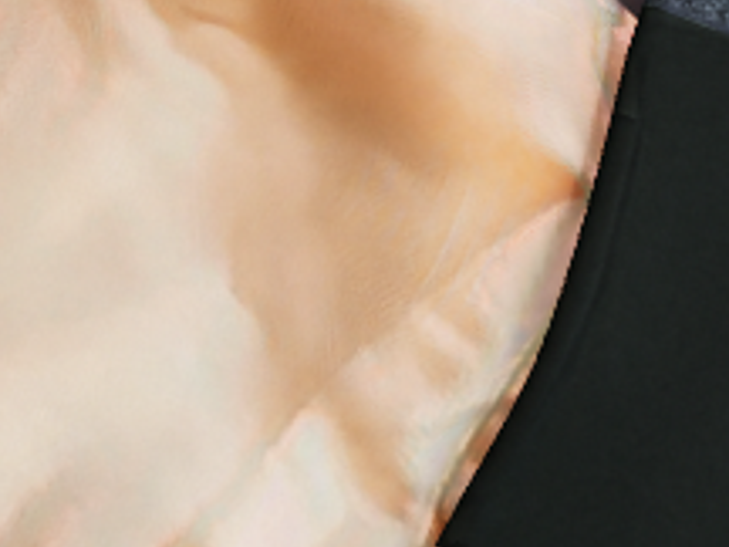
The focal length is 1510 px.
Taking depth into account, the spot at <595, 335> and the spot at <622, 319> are 0.8 cm apart.
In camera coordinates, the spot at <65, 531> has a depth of 34.7 cm.
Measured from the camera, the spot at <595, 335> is 36.5 cm away.
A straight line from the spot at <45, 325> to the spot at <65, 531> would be 4.8 cm long.
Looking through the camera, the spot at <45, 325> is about 35.8 cm away.
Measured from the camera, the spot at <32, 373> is 35.5 cm away.
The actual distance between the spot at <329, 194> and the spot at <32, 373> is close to 8.3 cm.
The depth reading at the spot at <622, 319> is 36.6 cm.
